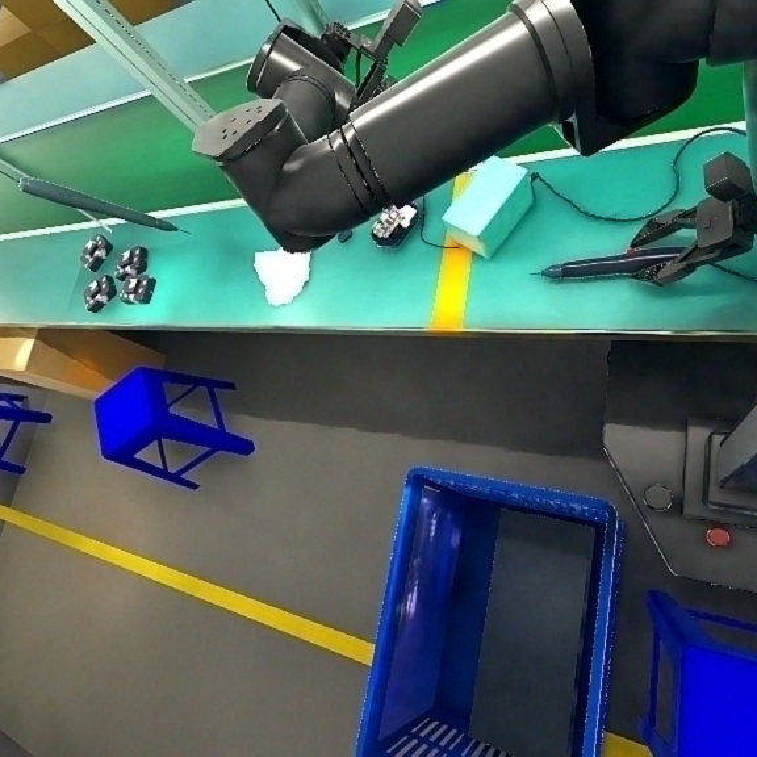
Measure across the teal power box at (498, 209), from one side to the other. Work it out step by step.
Real span: about 12.7 cm
Edge pixels: (466, 185), (517, 223)
Span in the image = sqrt((517 - 466)^2 + (223 - 185)^2) = 64 px
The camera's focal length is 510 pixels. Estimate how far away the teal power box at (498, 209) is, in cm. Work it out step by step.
Depth = focal length * real span / span in the image = 510 * 12.7 / 64 = 101.2 cm
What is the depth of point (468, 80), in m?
0.362
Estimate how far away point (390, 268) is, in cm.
112.4
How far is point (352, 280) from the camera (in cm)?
116.4
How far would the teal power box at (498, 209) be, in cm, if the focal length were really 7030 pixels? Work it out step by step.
Depth = focal length * real span / span in the image = 7030 * 12.7 / 64 = 1395.0 cm
